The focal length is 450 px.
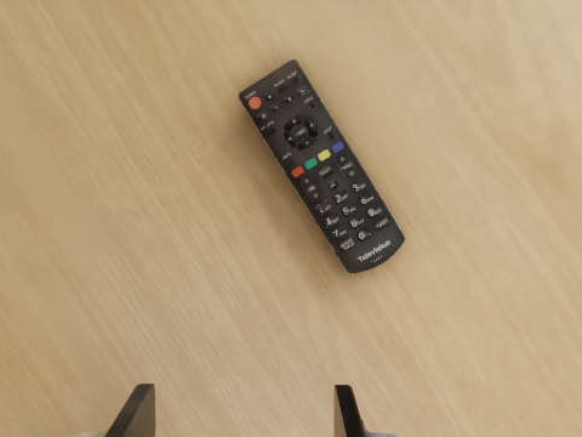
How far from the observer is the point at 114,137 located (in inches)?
13.57

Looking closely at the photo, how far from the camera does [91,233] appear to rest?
0.349 meters

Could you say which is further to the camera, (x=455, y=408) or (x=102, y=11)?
(x=455, y=408)

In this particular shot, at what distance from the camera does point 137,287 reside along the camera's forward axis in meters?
0.354

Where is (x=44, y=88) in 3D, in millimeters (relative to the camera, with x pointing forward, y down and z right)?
(340, -99, -187)

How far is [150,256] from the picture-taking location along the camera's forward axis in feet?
1.156

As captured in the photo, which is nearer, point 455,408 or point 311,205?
point 311,205

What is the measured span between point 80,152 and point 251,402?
0.237 metres

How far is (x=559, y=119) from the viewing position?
0.359 m

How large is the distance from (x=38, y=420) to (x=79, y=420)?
0.033 m

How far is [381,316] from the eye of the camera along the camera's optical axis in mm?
364

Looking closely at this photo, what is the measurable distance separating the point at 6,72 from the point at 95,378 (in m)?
0.245

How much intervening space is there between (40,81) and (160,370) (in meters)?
0.241

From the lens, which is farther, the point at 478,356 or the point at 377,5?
the point at 478,356

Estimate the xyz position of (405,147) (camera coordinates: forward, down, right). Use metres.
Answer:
(0.355, -0.055, 0.089)

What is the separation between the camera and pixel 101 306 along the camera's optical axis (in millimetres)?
353

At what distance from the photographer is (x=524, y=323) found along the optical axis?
0.369 m

